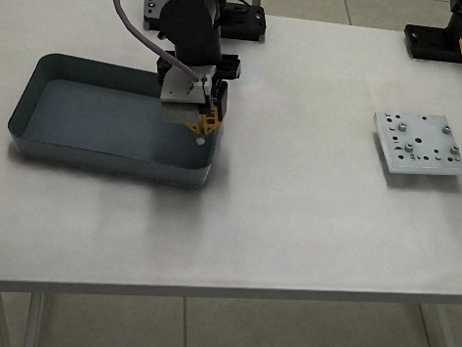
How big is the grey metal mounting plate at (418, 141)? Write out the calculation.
Physical span ≈ 11.5 cm
Opposite edges: (381, 142), (455, 144)
Apparent span = √((455 - 381)² + (144 - 142)²) = 74 px
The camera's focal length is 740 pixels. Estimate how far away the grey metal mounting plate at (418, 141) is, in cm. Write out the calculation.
Distance = focal length × physical span / apparent span = 740 × 11.5 / 74 = 115.0 cm
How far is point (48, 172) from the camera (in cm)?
97.6
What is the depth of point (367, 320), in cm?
186.9
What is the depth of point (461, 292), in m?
1.004
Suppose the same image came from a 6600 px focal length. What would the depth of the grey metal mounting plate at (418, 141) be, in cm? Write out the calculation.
Distance = focal length × physical span / apparent span = 6600 × 11.5 / 74 = 1025.7 cm
